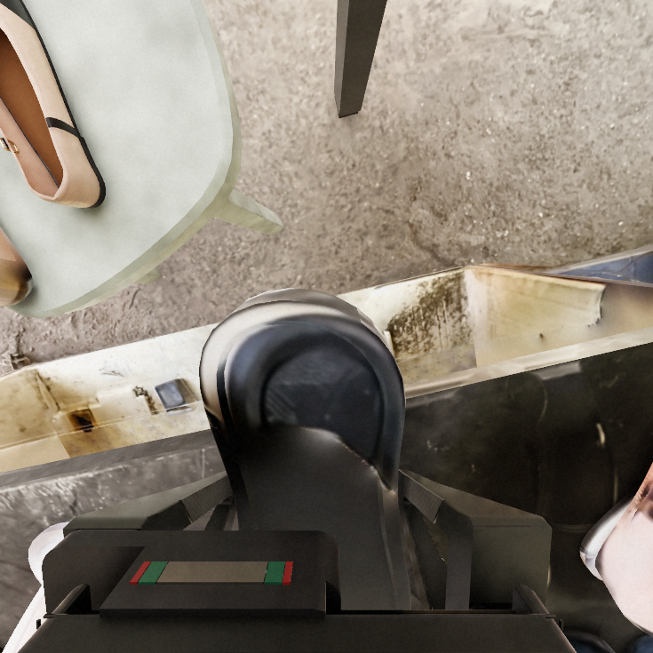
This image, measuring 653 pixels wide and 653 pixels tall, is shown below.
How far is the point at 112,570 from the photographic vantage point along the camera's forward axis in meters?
0.072

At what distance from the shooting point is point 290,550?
0.070 meters

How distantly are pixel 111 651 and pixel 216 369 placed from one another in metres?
0.073

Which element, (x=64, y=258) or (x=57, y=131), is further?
(x=64, y=258)

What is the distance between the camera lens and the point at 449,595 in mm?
91

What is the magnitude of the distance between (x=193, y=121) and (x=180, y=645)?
355 millimetres

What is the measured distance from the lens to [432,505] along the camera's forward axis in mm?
102

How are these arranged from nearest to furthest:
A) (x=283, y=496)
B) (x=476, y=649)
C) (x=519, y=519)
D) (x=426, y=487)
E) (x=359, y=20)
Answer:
(x=476, y=649), (x=519, y=519), (x=426, y=487), (x=283, y=496), (x=359, y=20)

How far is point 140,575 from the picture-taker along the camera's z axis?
0.063 metres

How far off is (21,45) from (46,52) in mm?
28

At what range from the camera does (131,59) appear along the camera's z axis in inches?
10.86

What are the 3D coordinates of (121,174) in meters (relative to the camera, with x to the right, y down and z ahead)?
(-0.199, -0.147, 0.299)

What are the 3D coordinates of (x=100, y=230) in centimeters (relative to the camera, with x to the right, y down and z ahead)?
(-22.9, -9.7, 31.3)

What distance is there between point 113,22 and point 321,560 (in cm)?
41.7

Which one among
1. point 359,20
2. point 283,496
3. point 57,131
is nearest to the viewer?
point 283,496

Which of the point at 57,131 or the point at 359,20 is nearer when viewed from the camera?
the point at 57,131

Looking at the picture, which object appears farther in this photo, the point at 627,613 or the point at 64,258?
the point at 64,258

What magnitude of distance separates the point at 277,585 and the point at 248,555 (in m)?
0.011

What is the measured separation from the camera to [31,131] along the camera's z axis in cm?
28.4

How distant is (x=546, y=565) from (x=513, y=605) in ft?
0.076

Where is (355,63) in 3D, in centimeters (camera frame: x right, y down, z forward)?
(4.1, -36.0, 42.2)

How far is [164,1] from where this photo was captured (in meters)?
0.265

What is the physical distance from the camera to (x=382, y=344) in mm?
107
